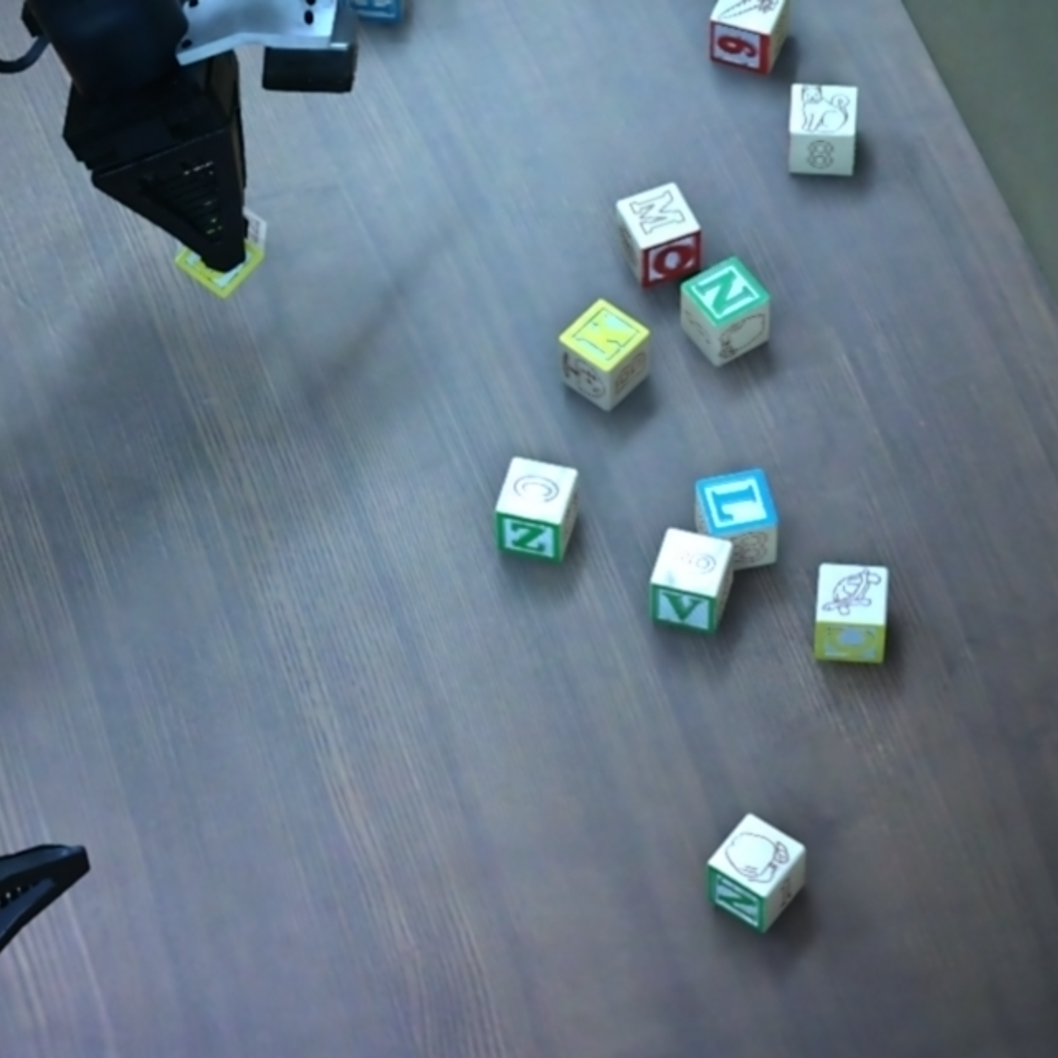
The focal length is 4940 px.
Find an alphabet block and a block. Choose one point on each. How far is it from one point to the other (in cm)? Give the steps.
Alphabet block: at (590, 352), depth: about 219.5 cm
Block: at (253, 247), depth: about 220.5 cm
Gap across the image: about 15.7 cm
Depth gap = 220.5 - 219.5 = 1.0 cm
Total distance = sqrt(gap across the image^2 + depth gap^2) = sqrt(15.7^2 + 1.0^2) = 15.7 cm
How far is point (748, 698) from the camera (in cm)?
212.3
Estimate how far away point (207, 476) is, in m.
2.20
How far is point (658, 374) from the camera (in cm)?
222.5
